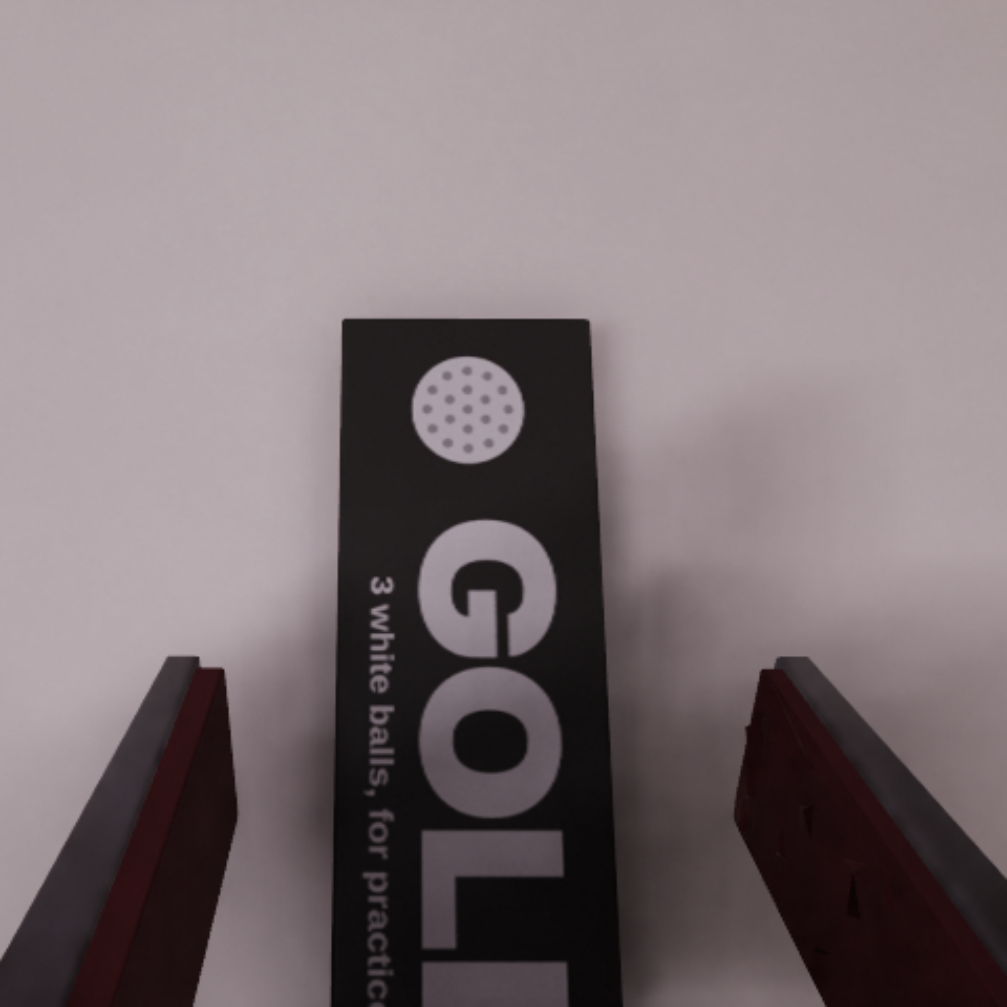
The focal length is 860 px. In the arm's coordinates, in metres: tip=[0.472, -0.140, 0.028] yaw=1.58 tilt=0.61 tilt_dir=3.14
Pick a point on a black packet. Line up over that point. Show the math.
Black packet: pixel (462, 462)
Going straight down, the gripper lands at: (463, 730)
Offset right in the image ≈ 0.000 m
Offset up in the image ≈ 0.042 m
Image right, in the arm's axes = (cos(yaw), sin(yaw)) = (cos(1.58), sin(1.58)) = (-0.009, 1.000)
Image up, in the arm's axes = (-sin(yaw), cos(yaw)) = (-1.000, -0.009)
Move = offset right * image right + offset up * image up = 0.000 * (-0.009, 1.000) + 0.042 * (-1.000, -0.009) = (-0.042, 0.000) m
New position = tip + move = (0.472, -0.140) + (-0.042, 0.000) = (0.430, -0.140) m
Distance to move = sqrt((-0.042)^2 + 0.000^2) = 0.042 m
Lined up already (within 0.02 m)? 0.042 >= 0.02, so no
